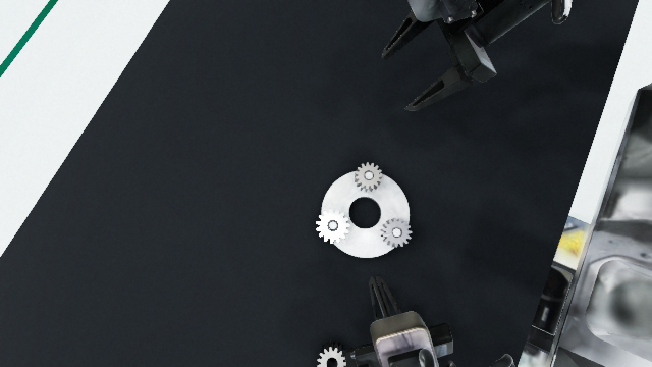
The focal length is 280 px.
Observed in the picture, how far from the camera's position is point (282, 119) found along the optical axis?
1.593 feet

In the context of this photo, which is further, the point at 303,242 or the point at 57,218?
the point at 57,218

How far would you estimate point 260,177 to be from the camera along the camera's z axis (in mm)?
467

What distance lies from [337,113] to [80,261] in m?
0.494

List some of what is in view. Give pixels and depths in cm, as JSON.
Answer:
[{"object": "larger silver gear", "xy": [341, 230], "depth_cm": 40.1}]

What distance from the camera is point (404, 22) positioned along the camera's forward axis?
0.318 metres

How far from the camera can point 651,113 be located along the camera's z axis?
1.563ft

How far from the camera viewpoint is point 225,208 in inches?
18.11

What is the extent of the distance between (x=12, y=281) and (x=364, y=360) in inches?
23.83

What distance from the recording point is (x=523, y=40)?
1.585 ft

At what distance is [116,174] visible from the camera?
487mm

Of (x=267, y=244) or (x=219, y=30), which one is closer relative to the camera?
(x=267, y=244)

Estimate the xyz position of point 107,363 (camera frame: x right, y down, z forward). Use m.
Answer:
(-0.333, 0.274, 0.424)

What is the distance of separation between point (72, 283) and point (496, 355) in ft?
2.160

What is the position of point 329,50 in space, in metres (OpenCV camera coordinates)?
(0.007, -0.243, 0.507)

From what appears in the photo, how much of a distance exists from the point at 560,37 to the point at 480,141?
0.790ft

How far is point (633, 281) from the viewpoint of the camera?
16.05 inches

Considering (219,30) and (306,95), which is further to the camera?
(219,30)
